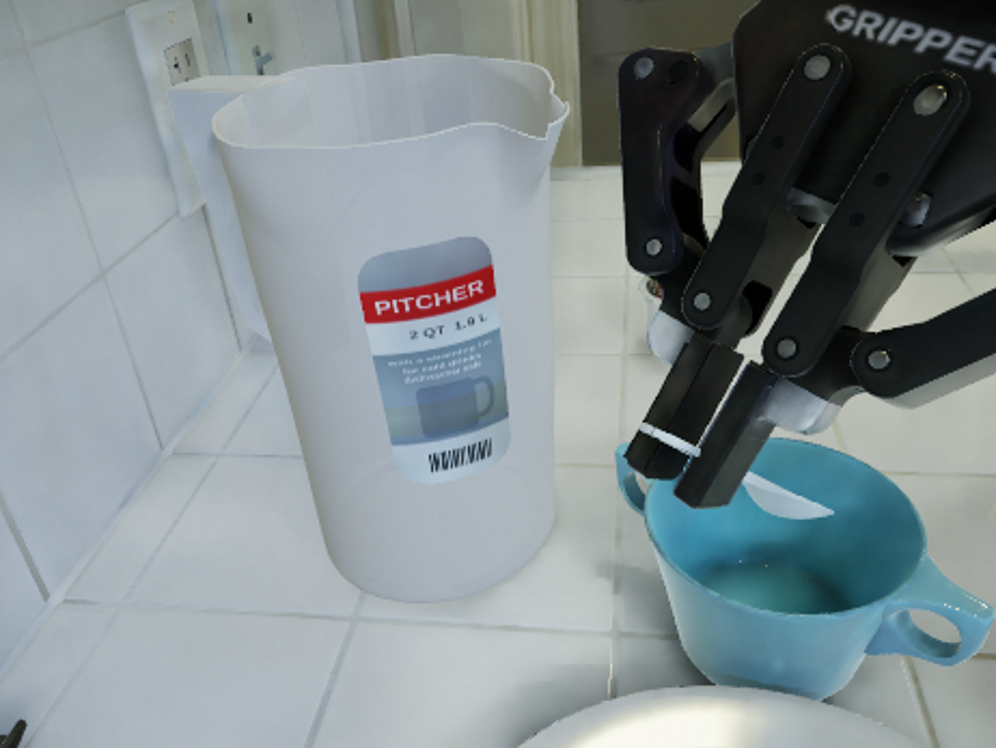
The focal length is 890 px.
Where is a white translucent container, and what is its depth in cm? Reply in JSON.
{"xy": [374, 225], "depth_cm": 29.0}
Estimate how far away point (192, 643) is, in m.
0.38
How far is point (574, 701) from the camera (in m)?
0.34
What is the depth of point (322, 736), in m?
0.34
